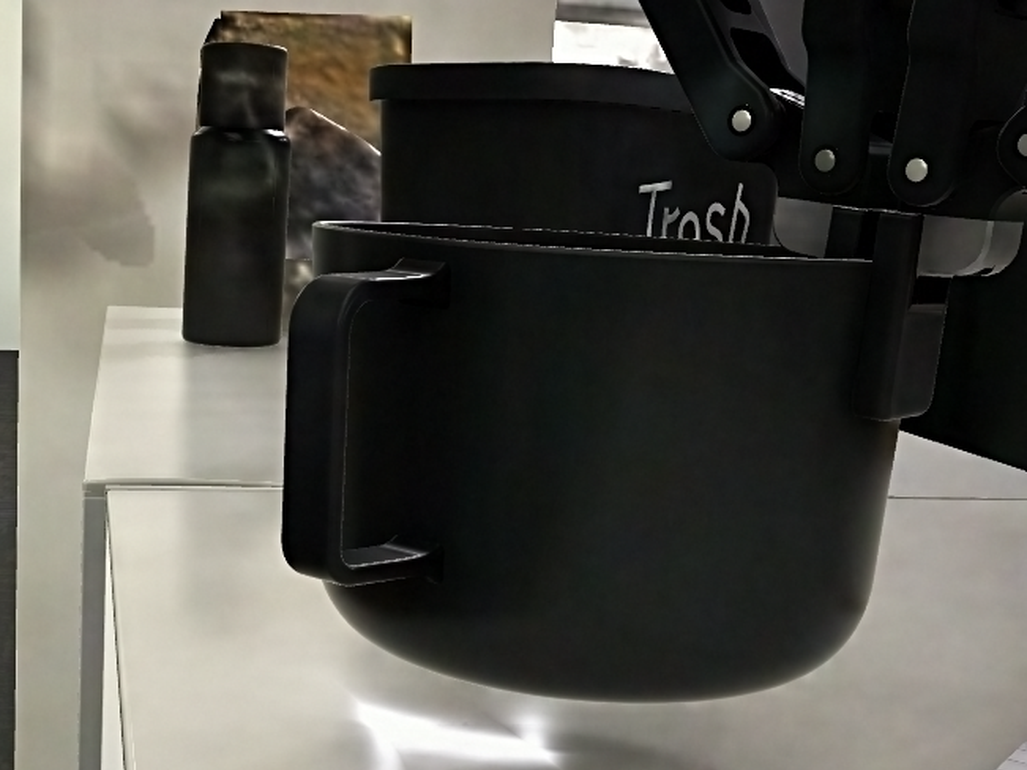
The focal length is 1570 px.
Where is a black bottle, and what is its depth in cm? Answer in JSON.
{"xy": [235, 122], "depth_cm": 115.8}
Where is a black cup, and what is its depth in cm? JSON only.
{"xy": [444, 448], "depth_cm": 28.7}
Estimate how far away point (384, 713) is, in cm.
36.4
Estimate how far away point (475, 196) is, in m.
0.617
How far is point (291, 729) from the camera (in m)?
0.349
